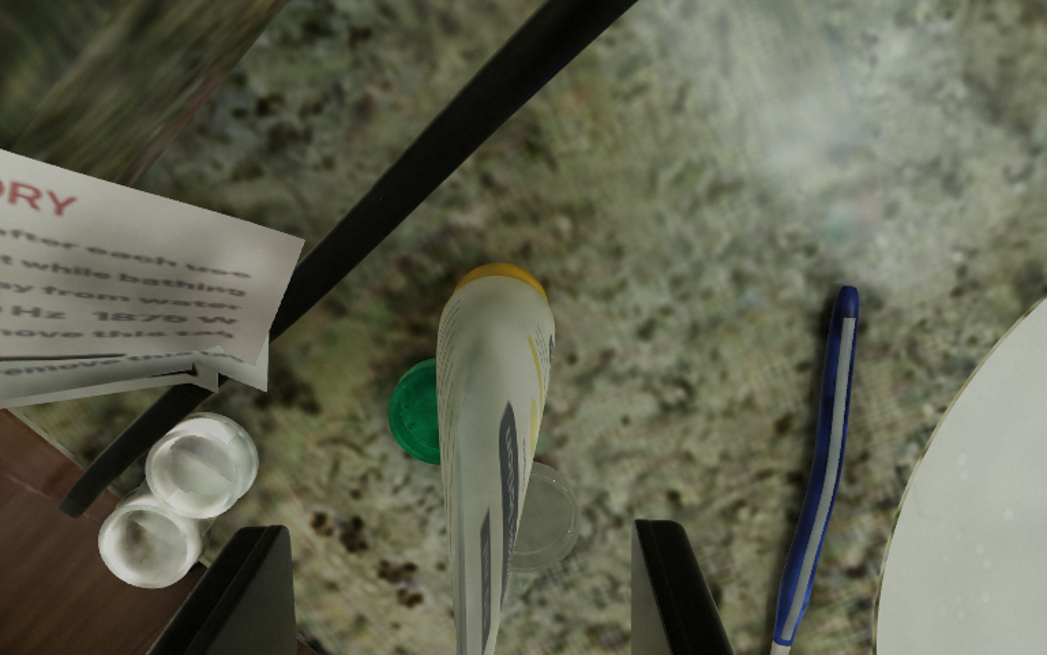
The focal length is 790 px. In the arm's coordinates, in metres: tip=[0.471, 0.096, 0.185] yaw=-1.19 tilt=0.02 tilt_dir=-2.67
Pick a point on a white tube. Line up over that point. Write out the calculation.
White tube: at (484, 412)
Where the gripper would land: (496, 312)
Error right in the picture ≈ 0.002 m
Error up in the picture ≈ 0.022 m, after correcting for the viewing angle (in raw pixels, the point is below the landing spot)
Picture right, in the arm's axes = (cos(yaw), sin(yaw)) = (cos(-1.19), sin(-1.19)) = (0.372, -0.928)
Picture up, in the arm's axes = (-sin(yaw), cos(yaw)) = (0.928, 0.372)
Move = error right * picture right + error up * picture up = 0.002 * (0.372, -0.928) + 0.022 * (0.928, 0.372) = (0.021, 0.006) m
Goal = tip + move = (0.471, 0.096) + (0.021, 0.006) = (0.492, 0.102) m
Distance to move = sqrt(0.021^2 + 0.006^2) = 0.022 m
Lined up already (within 0.02 m)? 0.022 >= 0.02, so no
